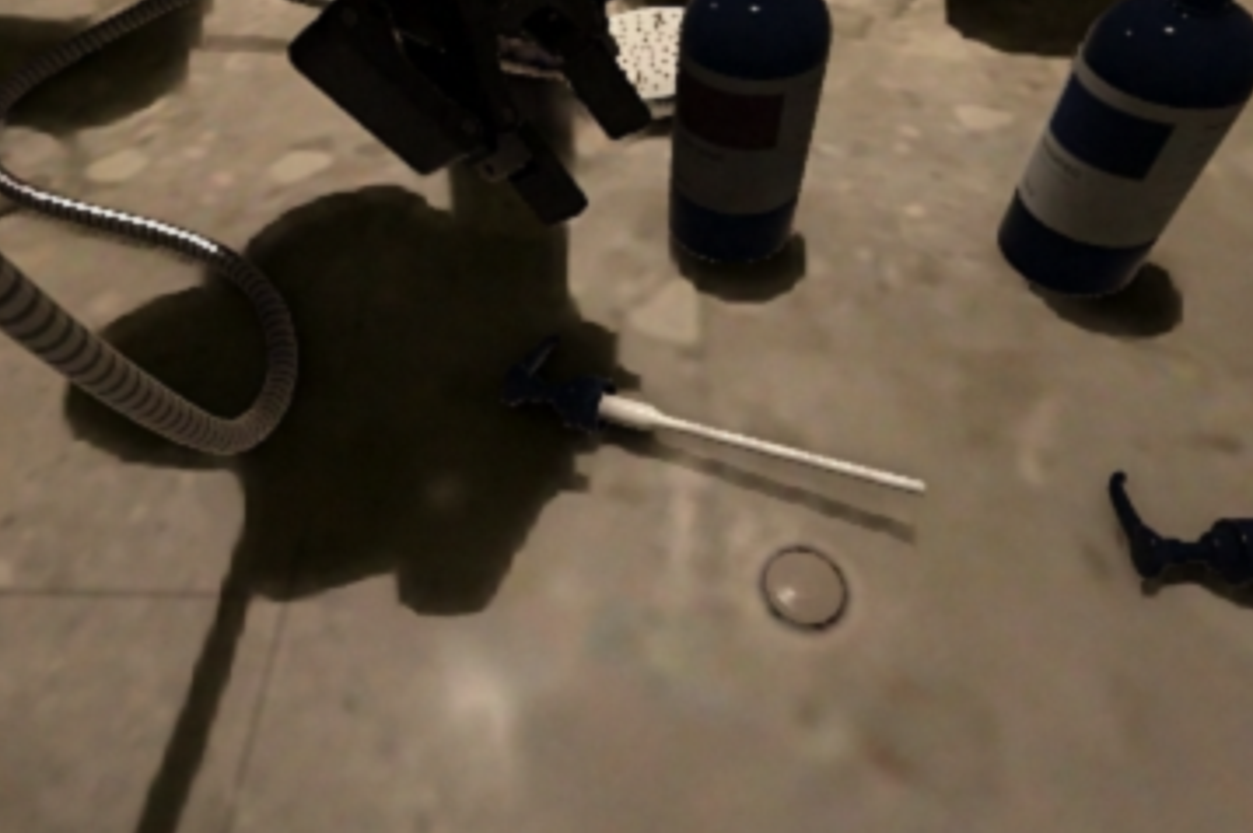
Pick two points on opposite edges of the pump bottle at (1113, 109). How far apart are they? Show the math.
Physical size ≈ 7.2 cm
Endpoints: (1064, 78), (1203, 167)
Size in pixels = √((1203 − 1064)² + (167 − 78)²) = 165 px
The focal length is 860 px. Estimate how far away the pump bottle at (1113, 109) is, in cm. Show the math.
Distance = focal length × physical size ÷ size in pixels = 860 × 7.2 ÷ 165 = 37.5 cm
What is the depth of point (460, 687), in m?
0.331
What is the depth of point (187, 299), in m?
0.470
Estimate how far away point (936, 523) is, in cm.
37.1
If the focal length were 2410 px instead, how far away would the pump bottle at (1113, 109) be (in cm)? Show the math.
Distance = focal length × physical size ÷ size in pixels = 2410 × 7.2 ÷ 165 = 105.2 cm
